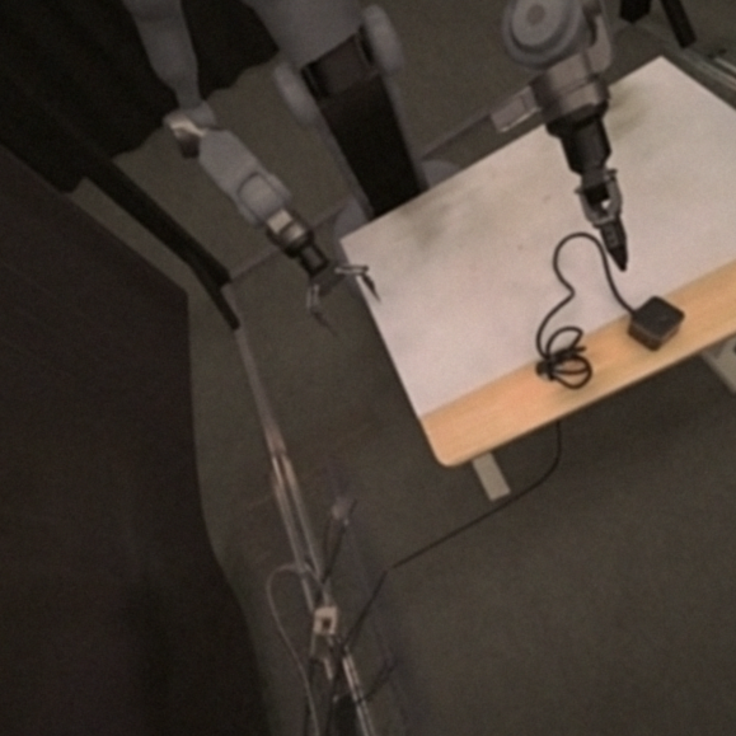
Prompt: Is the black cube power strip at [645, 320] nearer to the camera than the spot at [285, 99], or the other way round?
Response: black cube power strip at [645, 320]

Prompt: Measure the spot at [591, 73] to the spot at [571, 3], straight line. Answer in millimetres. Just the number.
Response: 74

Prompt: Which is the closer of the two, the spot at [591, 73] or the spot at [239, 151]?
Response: spot at [591, 73]

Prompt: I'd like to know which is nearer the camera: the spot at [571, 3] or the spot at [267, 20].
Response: spot at [571, 3]

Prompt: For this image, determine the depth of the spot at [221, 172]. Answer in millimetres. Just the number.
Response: 952

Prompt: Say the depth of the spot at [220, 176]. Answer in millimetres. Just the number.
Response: 951

